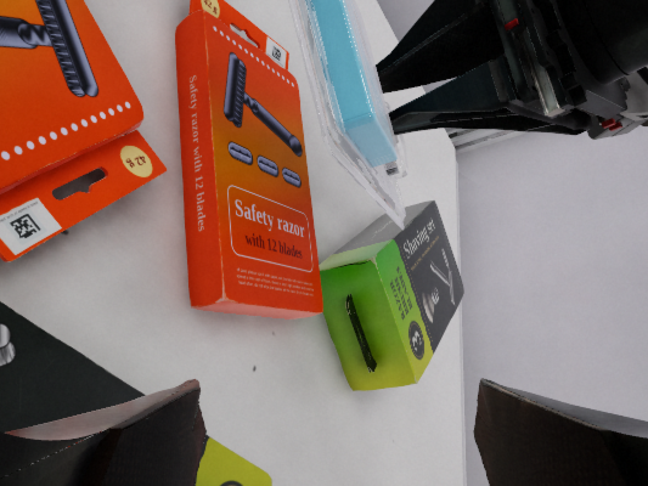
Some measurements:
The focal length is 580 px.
Between the orange shaving razor box at (x=236, y=270) and the surface at (x=345, y=244), the one closer to the camera is the orange shaving razor box at (x=236, y=270).
The surface at (x=133, y=339) appears at a camera distance of 26.9 centimetres.
The actual distance between the orange shaving razor box at (x=236, y=270) and the surface at (x=345, y=244) is close to 18.0 centimetres.
By my estimate, the surface at (x=164, y=145) is 31.9 centimetres from the camera.
The surface at (x=131, y=75) has a depth from the camera of 30.9 centimetres.
The camera's distance to the surface at (x=213, y=193) comes out to 31.0 centimetres.
